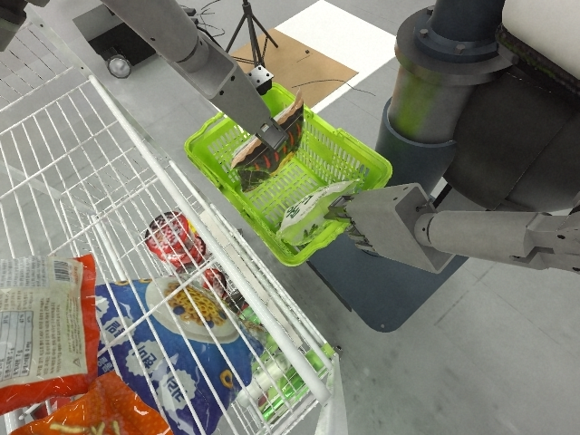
The snack rack @ x=335, y=402 — depth in cm? Answer in JSON.
Answer:
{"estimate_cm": 19.3}
Distance of the green basket @ x=235, y=198 from the lens in cm? Answer in JSON.
Answer:
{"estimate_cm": 47.9}
Please determine whether the tripod stand @ x=246, y=10 is closer to the camera than point x=200, y=200. Answer in JSON.
Answer:
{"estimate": false}
